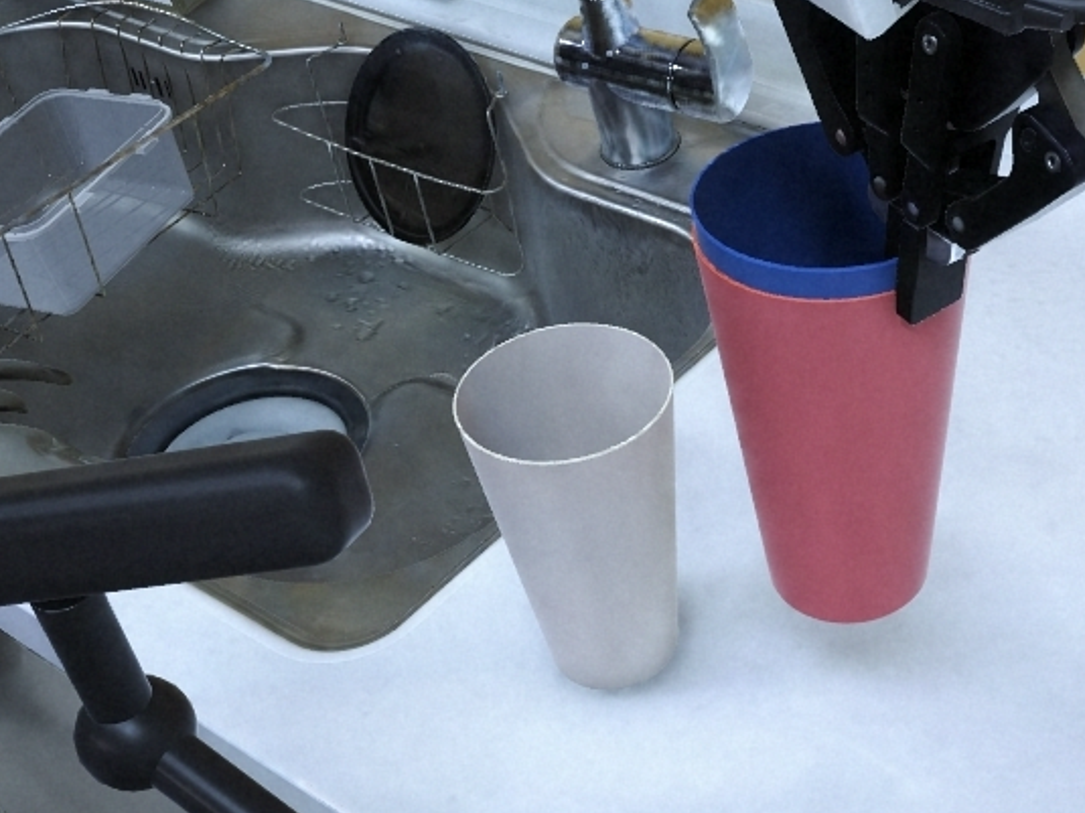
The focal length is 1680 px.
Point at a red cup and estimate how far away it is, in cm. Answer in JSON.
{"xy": [826, 428], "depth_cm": 54.0}
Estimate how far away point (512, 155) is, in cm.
123.7
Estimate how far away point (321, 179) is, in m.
1.384
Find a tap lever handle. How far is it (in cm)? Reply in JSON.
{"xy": [704, 69], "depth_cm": 104.2}
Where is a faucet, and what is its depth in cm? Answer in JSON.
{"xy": [627, 57], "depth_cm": 107.0}
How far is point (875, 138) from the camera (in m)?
0.473
